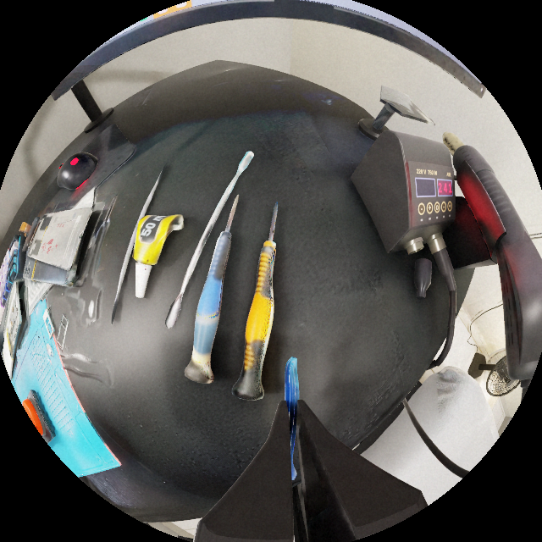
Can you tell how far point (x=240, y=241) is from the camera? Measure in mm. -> 144 millimeters
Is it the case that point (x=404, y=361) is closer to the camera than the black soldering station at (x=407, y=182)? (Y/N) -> N
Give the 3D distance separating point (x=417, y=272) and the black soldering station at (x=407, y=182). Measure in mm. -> 74 millimeters
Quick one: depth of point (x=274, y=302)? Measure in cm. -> 13.1 centimeters
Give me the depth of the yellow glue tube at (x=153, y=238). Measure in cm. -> 12.2 centimeters
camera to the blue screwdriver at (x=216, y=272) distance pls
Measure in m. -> 0.124 meters
